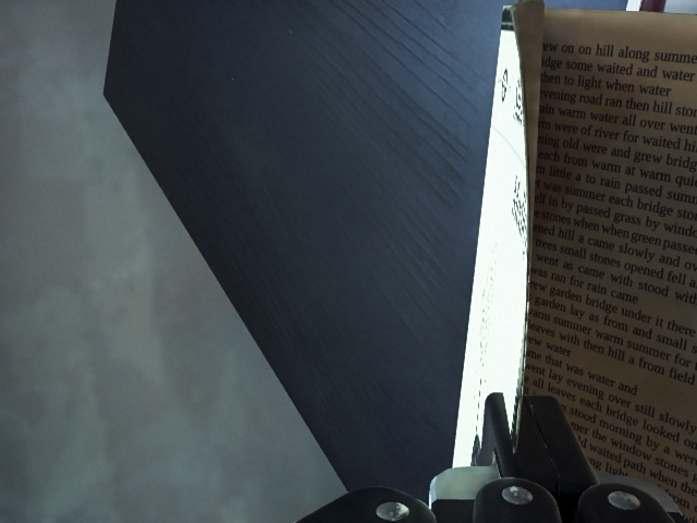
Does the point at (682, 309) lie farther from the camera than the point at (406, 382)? No
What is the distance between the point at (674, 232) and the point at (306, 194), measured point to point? ~9.8 inches
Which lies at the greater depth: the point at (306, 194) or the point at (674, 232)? The point at (306, 194)
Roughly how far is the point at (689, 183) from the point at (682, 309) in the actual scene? ~1.2 inches
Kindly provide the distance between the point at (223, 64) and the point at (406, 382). ~8.6 inches
